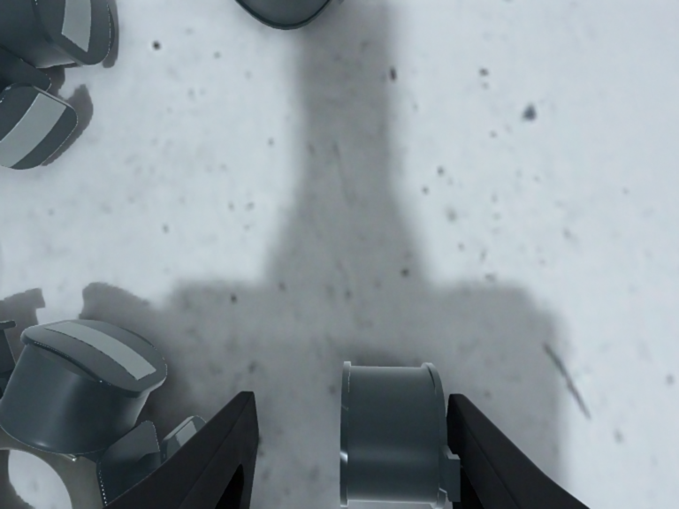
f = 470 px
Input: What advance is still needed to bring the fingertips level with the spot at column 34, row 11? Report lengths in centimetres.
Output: Something like 3.4 cm.
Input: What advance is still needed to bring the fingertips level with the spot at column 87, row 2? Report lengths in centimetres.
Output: Something like 5.2 cm.
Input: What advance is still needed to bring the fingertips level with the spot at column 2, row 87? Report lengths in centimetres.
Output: Something like 3.6 cm.
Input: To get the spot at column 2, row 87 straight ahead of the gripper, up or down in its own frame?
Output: Move up.
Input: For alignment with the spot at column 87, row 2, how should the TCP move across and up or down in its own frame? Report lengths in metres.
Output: Go 0.066 m left and 0.083 m up.
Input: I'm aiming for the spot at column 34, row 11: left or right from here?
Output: The spot at column 34, row 11? left.
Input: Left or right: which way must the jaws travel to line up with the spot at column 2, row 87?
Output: That's left.
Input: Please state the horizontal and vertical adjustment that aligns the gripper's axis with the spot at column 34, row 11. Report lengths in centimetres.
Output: The gripper should go 6.9 cm left and 8.1 cm up.
